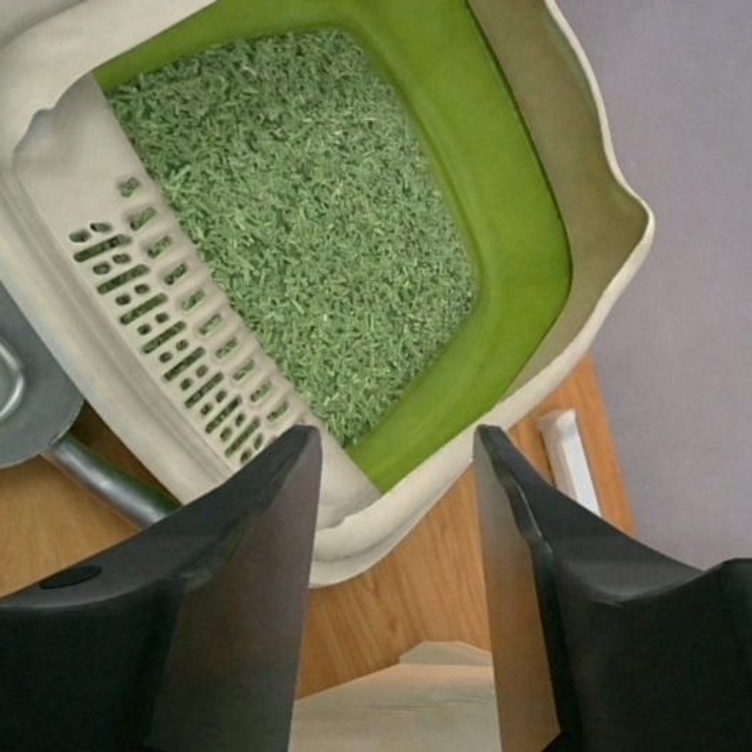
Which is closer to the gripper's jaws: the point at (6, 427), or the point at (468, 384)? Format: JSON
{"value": "point at (6, 427)"}
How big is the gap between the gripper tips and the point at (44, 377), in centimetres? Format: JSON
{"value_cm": 24.7}
